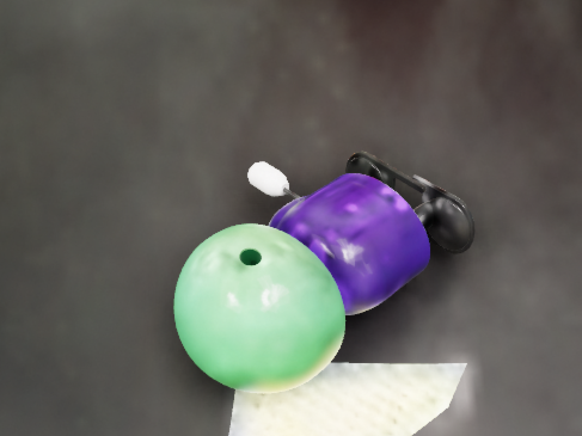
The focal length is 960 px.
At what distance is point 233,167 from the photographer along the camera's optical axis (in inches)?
9.06

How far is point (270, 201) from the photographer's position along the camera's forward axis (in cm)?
22.3

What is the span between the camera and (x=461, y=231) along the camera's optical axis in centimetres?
20.1

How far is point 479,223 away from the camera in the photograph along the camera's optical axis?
21.6cm

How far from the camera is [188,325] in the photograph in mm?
177

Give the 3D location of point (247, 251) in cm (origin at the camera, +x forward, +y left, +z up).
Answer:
(17.6, 0.8, -0.6)

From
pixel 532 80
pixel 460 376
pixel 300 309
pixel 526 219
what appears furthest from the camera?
pixel 532 80

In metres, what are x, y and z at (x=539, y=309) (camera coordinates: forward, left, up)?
(0.202, -0.052, -0.019)

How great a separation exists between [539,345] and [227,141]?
8.8cm

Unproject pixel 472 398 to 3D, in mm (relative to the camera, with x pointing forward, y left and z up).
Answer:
(191, -36, -36)

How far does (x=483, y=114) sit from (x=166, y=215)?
0.264 ft

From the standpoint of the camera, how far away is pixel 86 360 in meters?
0.201

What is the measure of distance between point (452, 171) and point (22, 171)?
104 millimetres

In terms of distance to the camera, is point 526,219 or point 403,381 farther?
point 526,219

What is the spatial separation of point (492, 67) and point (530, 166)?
3.3cm

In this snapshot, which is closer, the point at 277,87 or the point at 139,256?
the point at 139,256

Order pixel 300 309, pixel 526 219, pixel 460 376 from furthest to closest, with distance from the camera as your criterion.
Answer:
pixel 526 219
pixel 460 376
pixel 300 309

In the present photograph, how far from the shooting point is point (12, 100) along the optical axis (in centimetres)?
24.9

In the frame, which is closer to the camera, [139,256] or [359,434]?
[359,434]

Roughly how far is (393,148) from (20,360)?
9.8cm

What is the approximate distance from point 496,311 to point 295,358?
0.051 metres

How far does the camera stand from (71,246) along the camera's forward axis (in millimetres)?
219

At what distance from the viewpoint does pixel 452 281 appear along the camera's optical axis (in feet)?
0.681
